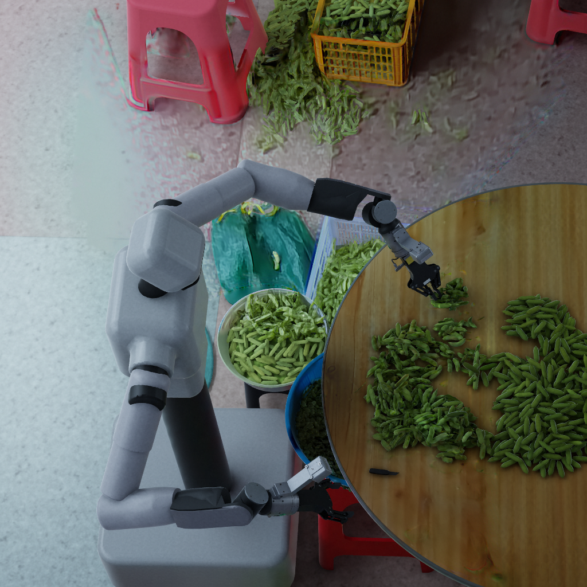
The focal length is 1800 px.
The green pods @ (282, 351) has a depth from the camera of 16.2 ft.
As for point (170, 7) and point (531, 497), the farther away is point (170, 7).
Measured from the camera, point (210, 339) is 17.8 ft away.
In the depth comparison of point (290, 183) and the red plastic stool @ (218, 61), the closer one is point (290, 183).
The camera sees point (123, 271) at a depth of 13.3 ft.
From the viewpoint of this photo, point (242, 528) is 15.8 ft away.
